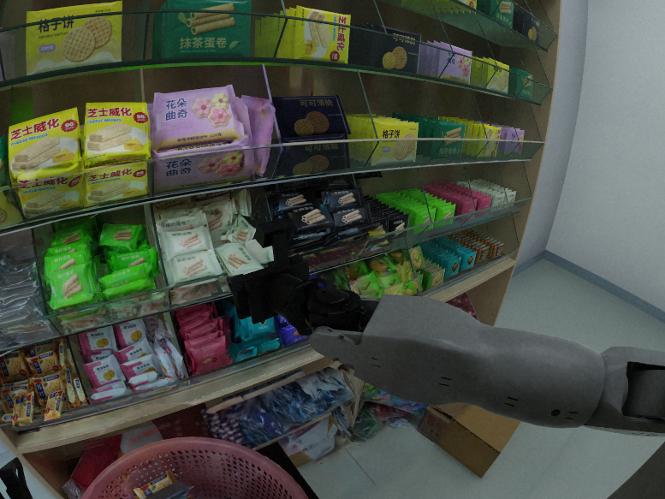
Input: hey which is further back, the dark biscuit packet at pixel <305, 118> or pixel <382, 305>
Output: The dark biscuit packet at pixel <305, 118>
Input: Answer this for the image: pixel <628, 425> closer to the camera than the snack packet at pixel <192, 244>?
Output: Yes
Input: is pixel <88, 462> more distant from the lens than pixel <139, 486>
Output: Yes
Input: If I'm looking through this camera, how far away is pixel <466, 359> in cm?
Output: 32.5 cm
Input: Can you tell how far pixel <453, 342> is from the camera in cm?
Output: 32.9 cm
